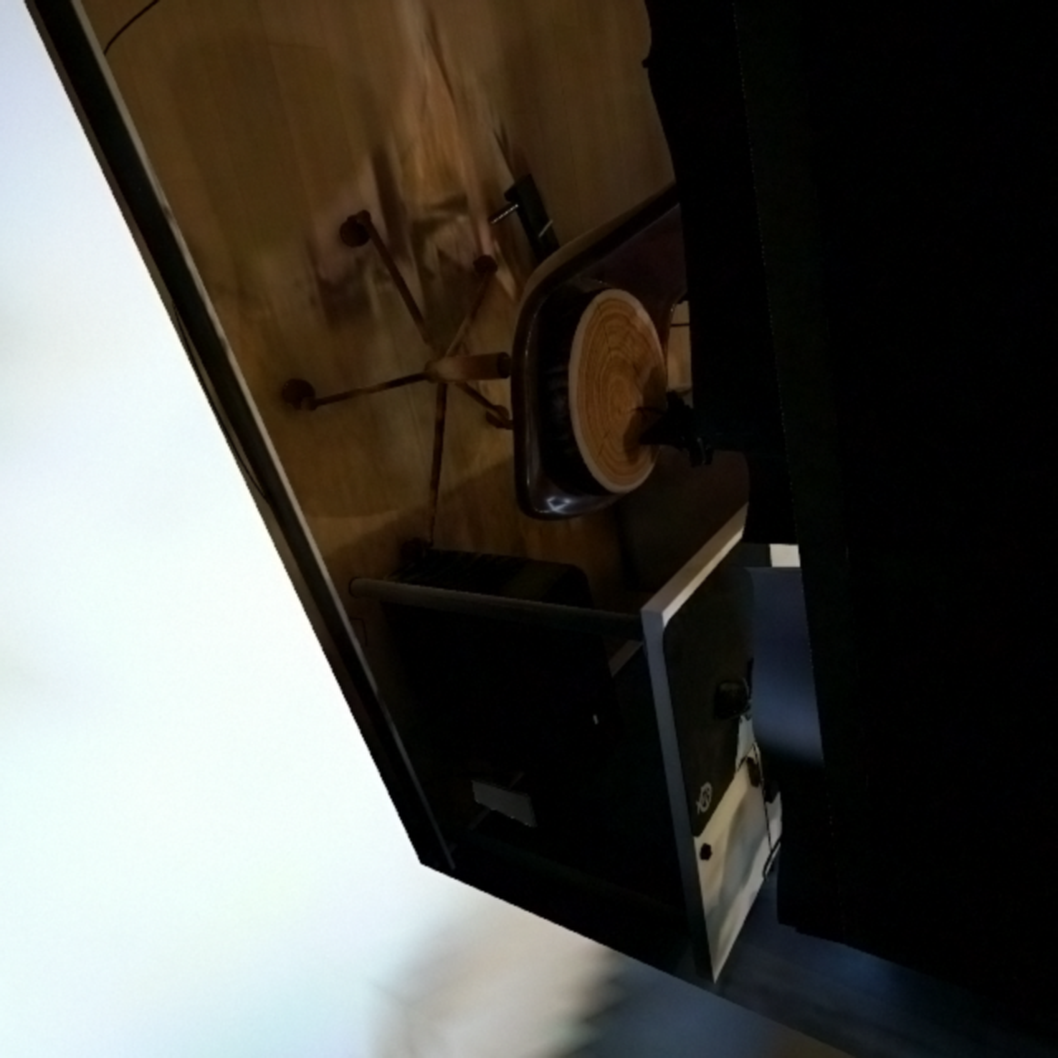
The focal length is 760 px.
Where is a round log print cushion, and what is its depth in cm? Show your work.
Position in the image: (587, 410)
Edges: (602, 287), (602, 495)
Size in pixels = 495 - 287 = 208 px
True size ≈ 35.1 cm
Distance from the camera = focal length * true size / size in pixels = 760 * 35.1 / 208 = 128.2 cm
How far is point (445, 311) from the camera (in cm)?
175.8
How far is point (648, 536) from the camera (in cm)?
239.3
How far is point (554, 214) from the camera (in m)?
2.080
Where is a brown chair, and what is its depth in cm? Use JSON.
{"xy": [592, 262], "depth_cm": 111.9}
